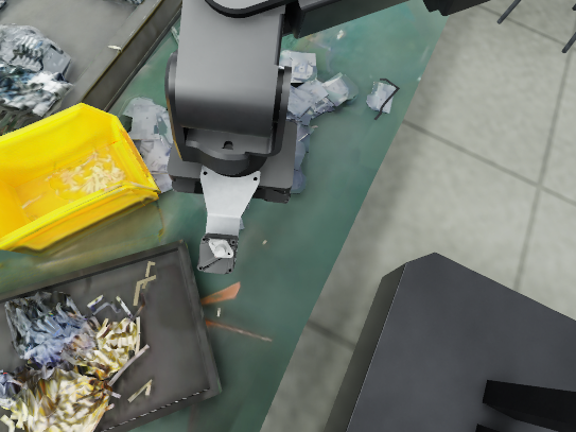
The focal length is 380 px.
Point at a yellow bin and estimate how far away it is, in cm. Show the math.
Pixel: (63, 143)
Opposite edges: (27, 125), (83, 237)
Size in pixels = √((83 − 27)² + (237 − 125)²) = 125 px
Real size ≈ 12.0 cm
Distance = focal length × real size / size in pixels = 380 × 12.0 / 125 = 36.5 cm
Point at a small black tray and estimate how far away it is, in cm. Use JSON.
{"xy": [174, 331], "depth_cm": 36.6}
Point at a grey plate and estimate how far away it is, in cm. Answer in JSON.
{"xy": [140, 125], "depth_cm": 45.2}
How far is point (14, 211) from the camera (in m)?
0.38
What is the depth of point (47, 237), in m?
0.35
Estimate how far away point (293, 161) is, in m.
0.32
